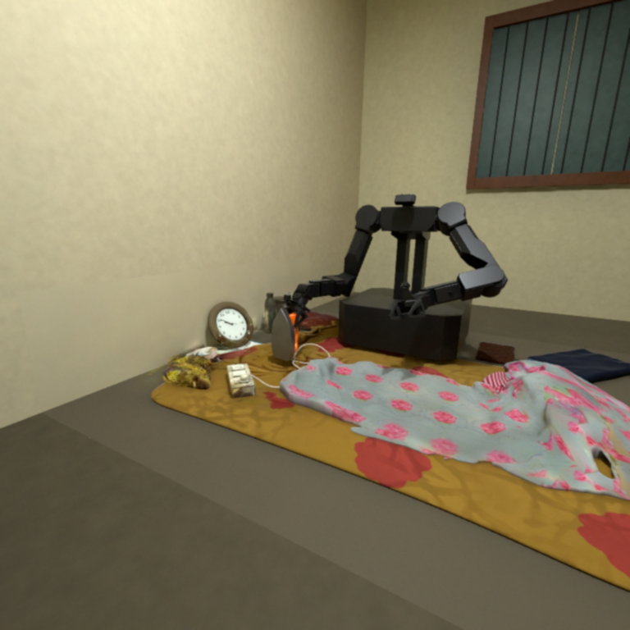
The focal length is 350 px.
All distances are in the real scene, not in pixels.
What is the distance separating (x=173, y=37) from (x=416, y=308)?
145.4 cm

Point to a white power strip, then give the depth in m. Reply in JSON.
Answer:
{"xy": [236, 385], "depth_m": 1.261}

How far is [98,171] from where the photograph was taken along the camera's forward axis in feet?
4.00

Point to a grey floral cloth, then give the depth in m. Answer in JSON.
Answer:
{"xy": [552, 424], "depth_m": 1.025}

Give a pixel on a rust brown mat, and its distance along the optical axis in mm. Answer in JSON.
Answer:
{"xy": [507, 354], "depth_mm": 1741}

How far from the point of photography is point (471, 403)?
1.25 metres

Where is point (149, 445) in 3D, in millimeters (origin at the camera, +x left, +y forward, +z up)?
(474, 999, -373)

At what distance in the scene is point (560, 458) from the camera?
0.93 m

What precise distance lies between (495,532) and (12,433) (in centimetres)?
132.3

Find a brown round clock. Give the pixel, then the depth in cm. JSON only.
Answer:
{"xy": [231, 320], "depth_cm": 181.4}

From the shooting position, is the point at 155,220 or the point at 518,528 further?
the point at 155,220

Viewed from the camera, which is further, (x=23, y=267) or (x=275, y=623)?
(x=23, y=267)

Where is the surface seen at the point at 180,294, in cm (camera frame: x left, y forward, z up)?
(61.8, 159.6, 9.6)

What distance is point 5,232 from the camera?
3.338 ft

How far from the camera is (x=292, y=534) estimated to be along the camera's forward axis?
715 mm

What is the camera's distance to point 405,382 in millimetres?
1407

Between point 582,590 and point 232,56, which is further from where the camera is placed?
point 232,56

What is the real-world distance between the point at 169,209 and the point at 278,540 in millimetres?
1319

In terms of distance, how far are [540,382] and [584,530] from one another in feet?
1.73

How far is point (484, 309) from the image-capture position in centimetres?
277.2

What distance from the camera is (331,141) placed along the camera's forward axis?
2.65 meters
